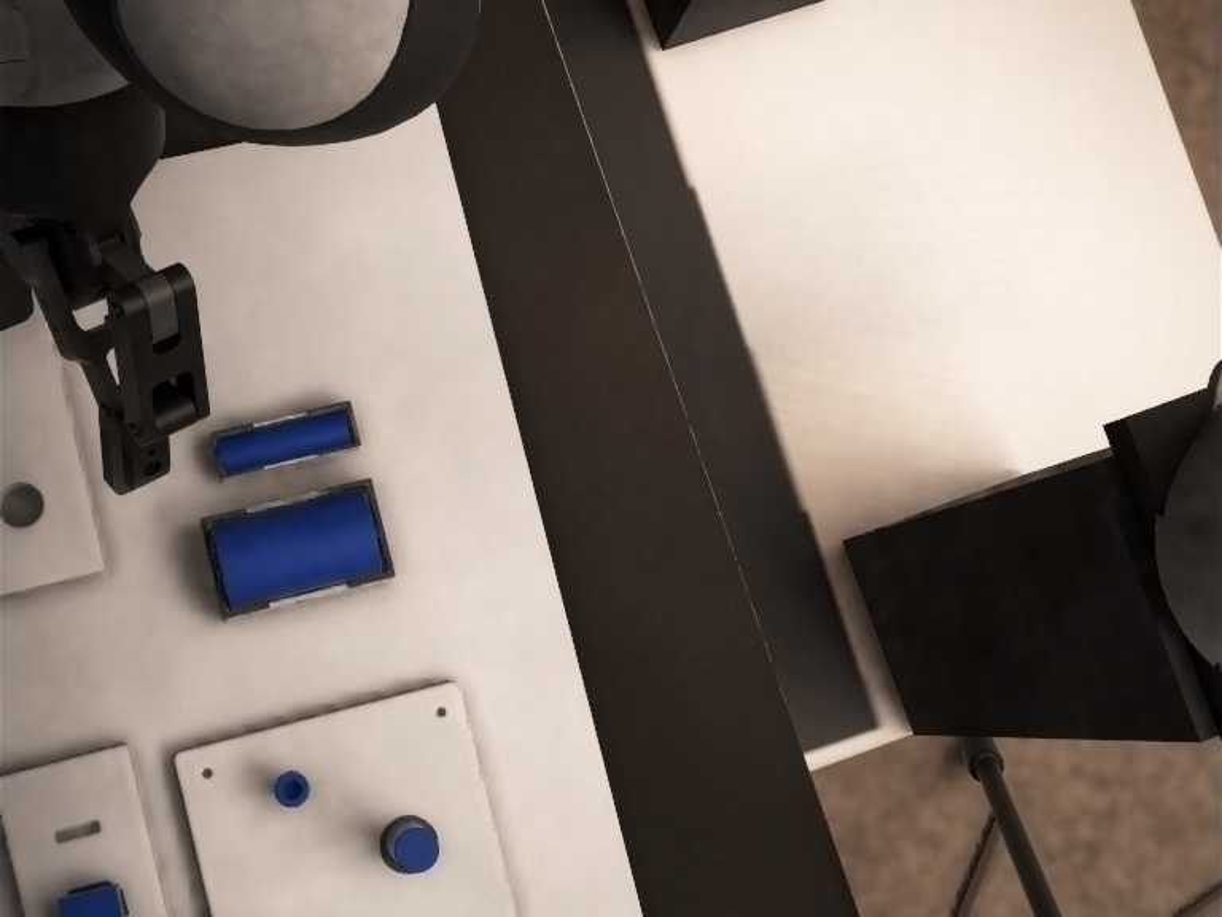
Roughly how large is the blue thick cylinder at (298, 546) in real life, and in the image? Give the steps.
Actual size ≈ 6.2 cm
Edges: (219, 566), (380, 527)
Size in pixels = sqrt((380 - 219)^2 + (566 - 527)^2) = 166 px
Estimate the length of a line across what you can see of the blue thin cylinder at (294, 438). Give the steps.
Actual size ≈ 5.0 cm
Edges: (219, 457), (349, 426)
Size in pixels = sqrt((349 - 219)^2 + (457 - 426)^2) = 134 px
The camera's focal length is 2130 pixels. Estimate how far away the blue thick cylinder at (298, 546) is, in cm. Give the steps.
Distance = focal length * actual size / size in pixels = 2130 * 6.2 / 166 = 79.6 cm
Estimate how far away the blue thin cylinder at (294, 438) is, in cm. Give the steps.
Distance = focal length * actual size / size in pixels = 2130 * 5.0 / 134 = 79.5 cm
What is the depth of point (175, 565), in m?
0.813
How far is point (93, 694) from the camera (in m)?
0.802
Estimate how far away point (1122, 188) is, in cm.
151.9
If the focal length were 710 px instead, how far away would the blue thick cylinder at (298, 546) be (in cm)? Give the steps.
Distance = focal length * actual size / size in pixels = 710 * 6.2 / 166 = 26.5 cm
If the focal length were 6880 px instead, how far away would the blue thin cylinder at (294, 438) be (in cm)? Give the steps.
Distance = focal length * actual size / size in pixels = 6880 * 5.0 / 134 = 256.7 cm
